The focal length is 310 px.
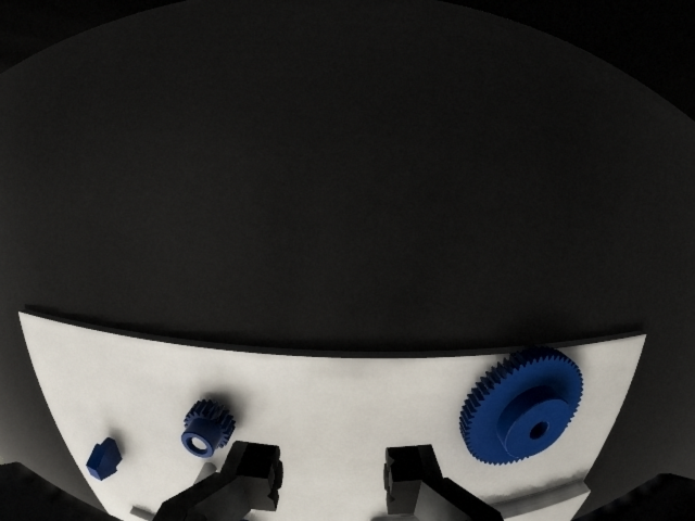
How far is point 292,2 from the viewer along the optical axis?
0.319 ft

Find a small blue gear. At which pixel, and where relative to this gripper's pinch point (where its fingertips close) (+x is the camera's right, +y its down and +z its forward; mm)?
(206, 415), offset (-55, 0, 23)

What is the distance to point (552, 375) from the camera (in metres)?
0.107

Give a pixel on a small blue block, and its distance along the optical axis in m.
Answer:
(100, 464), 0.113 m

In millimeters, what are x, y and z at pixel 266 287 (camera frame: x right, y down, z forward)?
(-32, 10, 119)

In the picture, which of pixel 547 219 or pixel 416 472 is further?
pixel 547 219

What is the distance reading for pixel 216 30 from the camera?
100 mm

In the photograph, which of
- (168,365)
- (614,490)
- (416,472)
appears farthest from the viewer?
(614,490)

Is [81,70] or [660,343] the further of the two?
[660,343]

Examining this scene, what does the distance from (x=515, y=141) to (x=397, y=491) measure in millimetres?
130

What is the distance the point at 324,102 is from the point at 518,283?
106mm

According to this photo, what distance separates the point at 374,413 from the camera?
122 mm

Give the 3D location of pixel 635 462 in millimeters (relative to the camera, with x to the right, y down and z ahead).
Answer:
(248, 174, 143)

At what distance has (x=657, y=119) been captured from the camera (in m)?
0.099

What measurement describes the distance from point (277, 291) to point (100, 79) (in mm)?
141

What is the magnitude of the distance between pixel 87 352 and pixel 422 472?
16.9cm

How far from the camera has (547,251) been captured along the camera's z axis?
0.374 feet

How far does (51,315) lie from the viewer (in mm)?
126

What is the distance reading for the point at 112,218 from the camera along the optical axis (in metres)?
0.115

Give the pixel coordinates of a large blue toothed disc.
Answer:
[545, 405]
